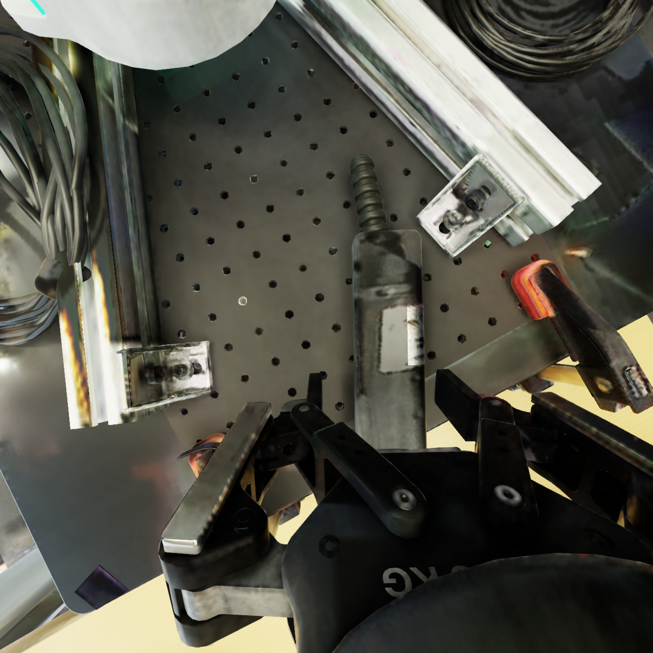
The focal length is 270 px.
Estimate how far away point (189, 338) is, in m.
0.201
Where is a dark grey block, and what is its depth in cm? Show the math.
Pixel: (386, 343)
Endpoints: (352, 302), (422, 300)
Size in the image = sqrt((422 - 352)^2 + (302 - 300)^2) = 70 px
Physical size ≈ 4.4 cm
Distance from the camera = focal length * physical size / size in the image = 270 * 4.4 / 70 = 17.0 cm
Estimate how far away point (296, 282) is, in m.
0.202
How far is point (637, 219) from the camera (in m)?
0.213
